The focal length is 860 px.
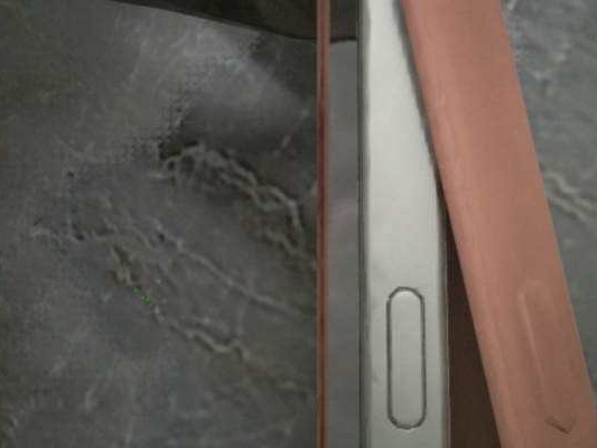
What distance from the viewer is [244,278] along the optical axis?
17.4 centimetres

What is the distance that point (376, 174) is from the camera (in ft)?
0.239

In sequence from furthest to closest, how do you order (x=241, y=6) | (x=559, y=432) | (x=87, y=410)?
(x=87, y=410) > (x=241, y=6) > (x=559, y=432)

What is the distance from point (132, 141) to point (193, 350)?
0.181 feet

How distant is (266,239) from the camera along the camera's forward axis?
6.90 inches

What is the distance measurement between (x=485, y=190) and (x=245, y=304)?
0.348 ft

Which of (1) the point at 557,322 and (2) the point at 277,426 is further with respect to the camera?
(2) the point at 277,426

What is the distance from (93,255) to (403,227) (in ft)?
0.434

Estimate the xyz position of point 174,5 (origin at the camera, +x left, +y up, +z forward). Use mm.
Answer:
(23, 40, 158)

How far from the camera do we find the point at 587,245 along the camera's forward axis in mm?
148

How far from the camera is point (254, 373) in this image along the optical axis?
0.165 metres

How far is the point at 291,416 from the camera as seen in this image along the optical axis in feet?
0.520

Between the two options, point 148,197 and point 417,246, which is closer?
point 417,246

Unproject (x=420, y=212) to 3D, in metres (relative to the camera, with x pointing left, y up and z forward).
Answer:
(-0.010, 0.001, 0.072)

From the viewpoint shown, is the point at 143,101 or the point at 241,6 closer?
the point at 241,6

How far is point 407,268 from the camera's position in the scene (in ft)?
0.235

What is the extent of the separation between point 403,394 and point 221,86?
136mm

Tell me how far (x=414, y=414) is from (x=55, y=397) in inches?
5.11

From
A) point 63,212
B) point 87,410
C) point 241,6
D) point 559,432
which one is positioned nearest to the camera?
point 559,432

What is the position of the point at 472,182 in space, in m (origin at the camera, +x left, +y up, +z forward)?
(-0.014, 0.003, 0.070)

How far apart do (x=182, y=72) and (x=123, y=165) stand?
0.026 m

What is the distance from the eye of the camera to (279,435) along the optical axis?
0.158m

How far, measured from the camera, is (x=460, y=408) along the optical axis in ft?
0.289
